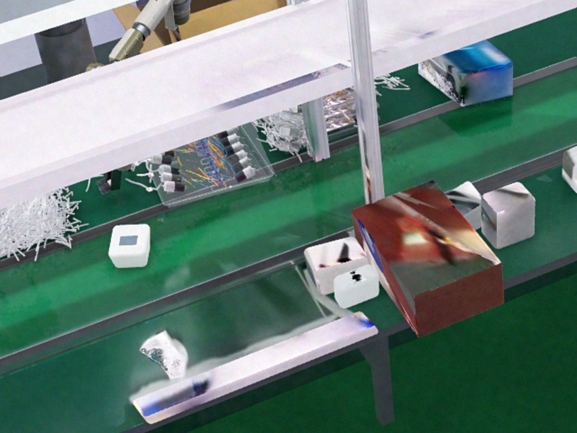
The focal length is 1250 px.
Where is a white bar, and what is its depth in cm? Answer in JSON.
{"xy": [203, 386], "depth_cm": 276.8}
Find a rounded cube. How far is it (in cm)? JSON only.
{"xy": [504, 221], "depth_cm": 297.3}
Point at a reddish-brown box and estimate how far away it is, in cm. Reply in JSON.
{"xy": [410, 229], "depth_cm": 292.7}
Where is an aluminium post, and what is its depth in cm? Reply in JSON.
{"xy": [314, 138], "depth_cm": 330.5}
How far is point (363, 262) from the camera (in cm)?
295.0
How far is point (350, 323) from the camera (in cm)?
286.3
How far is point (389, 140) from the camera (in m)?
3.398
